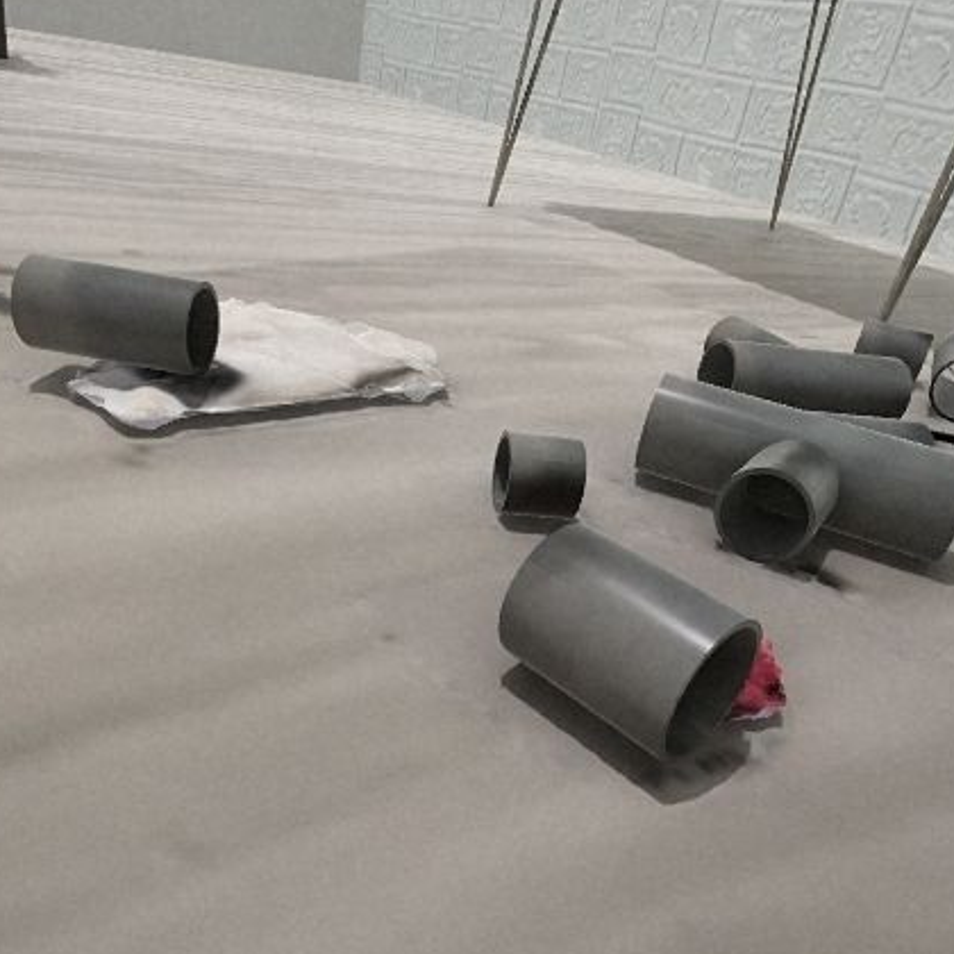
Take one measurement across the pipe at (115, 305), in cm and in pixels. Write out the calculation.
Real size ≈ 2.9 cm
Opposite edges: (106, 360), (122, 268)
Apparent size = √((122 − 106)² + (360 − 268)²) = 93 px
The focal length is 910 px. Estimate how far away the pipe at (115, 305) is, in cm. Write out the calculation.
Depth = focal length × real size ÷ apparent size = 910 × 2.9 ÷ 93 = 28.4 cm
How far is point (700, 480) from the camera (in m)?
0.306
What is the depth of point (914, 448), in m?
0.287
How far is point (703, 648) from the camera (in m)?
0.169
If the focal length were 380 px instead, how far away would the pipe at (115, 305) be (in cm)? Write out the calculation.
Depth = focal length × real size ÷ apparent size = 380 × 2.9 ÷ 93 = 11.8 cm
